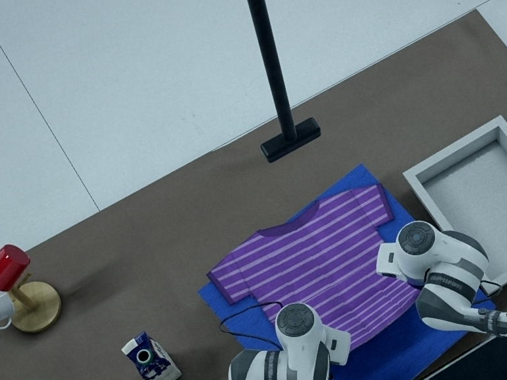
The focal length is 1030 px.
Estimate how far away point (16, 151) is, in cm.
265.4
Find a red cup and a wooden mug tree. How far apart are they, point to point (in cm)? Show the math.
Red cup: pixel (1, 280), depth ≈ 223.2 cm
Wooden mug tree: pixel (32, 295), depth ≈ 249.6 cm
Offset across the image ≈ 5.7 cm
Depth offset = 249.6 - 223.2 = 26.4 cm
Distance = √(offset across the image² + depth offset²) = √(5.7² + 26.4²) = 27.0 cm
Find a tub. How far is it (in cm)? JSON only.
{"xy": [506, 179], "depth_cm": 261.0}
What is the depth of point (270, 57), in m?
1.41
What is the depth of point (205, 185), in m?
2.61
